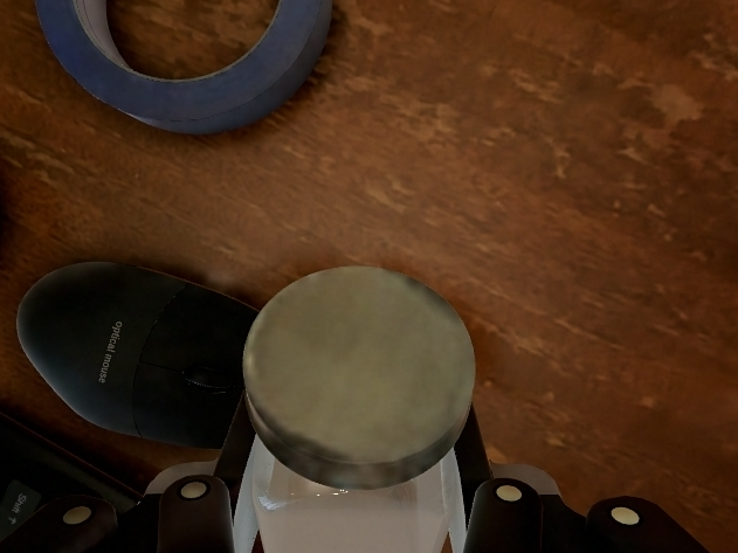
To line the gripper up with the blue tape roll at (77,29), it needs to move 11 centimeters left.
The along-axis distance from the fingertips to the blue tape roll at (77,29) works out to 12 centimeters.
Distance from the claw tips to the black mouse at (126,325) is estimated at 12 centimeters.
From the wrist cam's viewpoint, getting the tool on the blue tape roll at (77,29) means going up.
